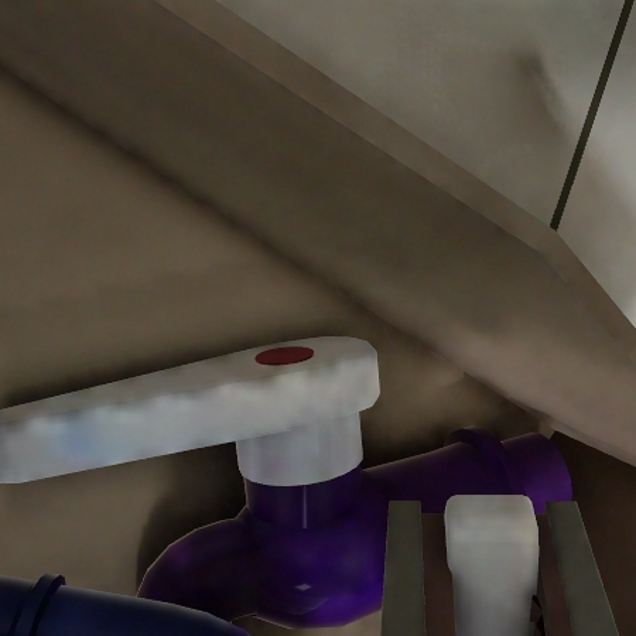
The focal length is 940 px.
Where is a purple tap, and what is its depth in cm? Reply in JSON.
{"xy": [286, 447], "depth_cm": 15.1}
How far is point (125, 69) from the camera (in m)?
0.114
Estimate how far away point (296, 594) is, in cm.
15.4
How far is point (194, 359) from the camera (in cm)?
16.2
